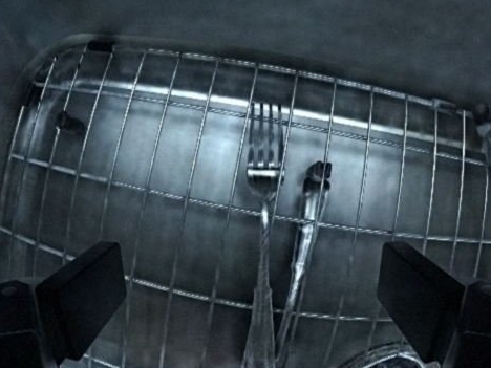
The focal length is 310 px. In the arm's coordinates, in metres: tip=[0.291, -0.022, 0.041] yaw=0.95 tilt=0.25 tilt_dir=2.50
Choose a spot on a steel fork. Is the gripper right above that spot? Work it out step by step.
Steel fork: at (264, 351)
Spot straight below the gripper: (251, 231)
Error right in the picture: about 0.008 m
Error up in the picture: about -0.075 m
Picture right, in the arm's axes = (cos(yaw), sin(yaw)) = (cos(0.95), sin(0.95)) = (0.582, 0.813)
Picture up, in the arm's axes = (-sin(yaw), cos(yaw)) = (-0.813, 0.582)
Move = error right * picture right + error up * picture up = 0.008 * (0.582, 0.813) + (-0.075) * (-0.813, 0.582) = (0.066, -0.037) m
New position = tip + move = (0.291, -0.022) + (0.066, -0.037) = (0.357, -0.059) m
Distance to move = sqrt(0.066^2 + (-0.037)^2) = 0.076 m
Lined up (within 0.02 m)? 0.076 >= 0.02, so no
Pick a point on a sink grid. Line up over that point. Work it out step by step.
Sink grid: at (319, 169)
Spot straight below the gripper: (251, 231)
Error right in the picture: about 0.042 m
Error up in the picture: about 0.041 m
Picture right, in the arm's axes = (cos(yaw), sin(yaw)) = (cos(0.95), sin(0.95)) = (0.582, 0.813)
Picture up, in the arm's axes = (-sin(yaw), cos(yaw)) = (-0.813, 0.582)
Move = error right * picture right + error up * picture up = 0.042 * (0.582, 0.813) + 0.041 * (-0.813, 0.582) = (-0.009, 0.058) m
New position = tip + move = (0.291, -0.022) + (-0.009, 0.058) = (0.282, 0.036) m
Distance to move = sqrt((-0.009)^2 + 0.058^2) = 0.059 m
Already lined up (within 0.02 m)? 0.059 >= 0.02, so no
